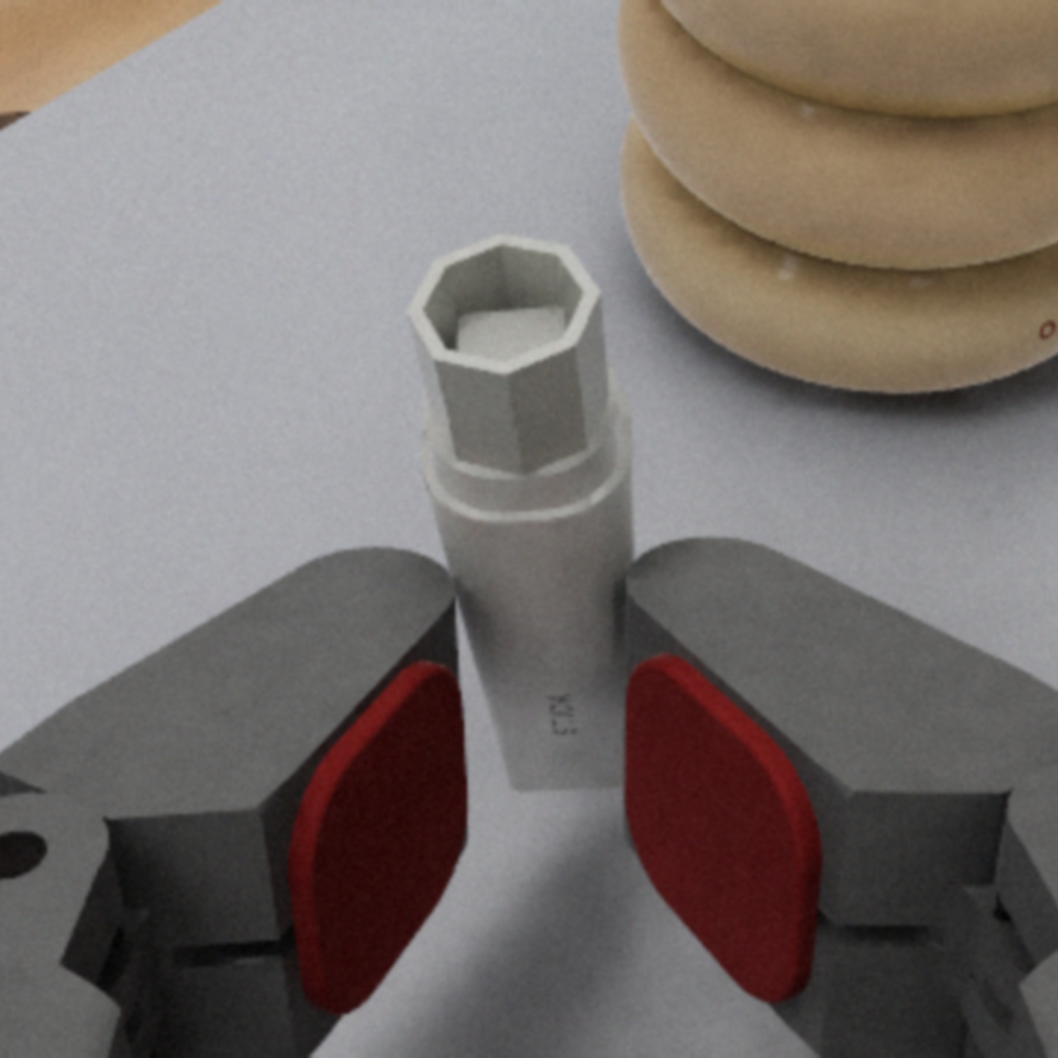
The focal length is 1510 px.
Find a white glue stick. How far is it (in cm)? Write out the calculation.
Pixel: (521, 459)
Opposite edges: (438, 523), (631, 504)
Span in the image = sqrt((631 - 438)^2 + (523 - 504)^2) = 194 px
True span ≈ 2.0 cm
Distance = focal length * true span / span in the image = 1510 * 2.0 / 194 = 15.6 cm
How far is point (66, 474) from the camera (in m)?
0.288
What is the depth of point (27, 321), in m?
0.314
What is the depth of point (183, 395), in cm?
29.8
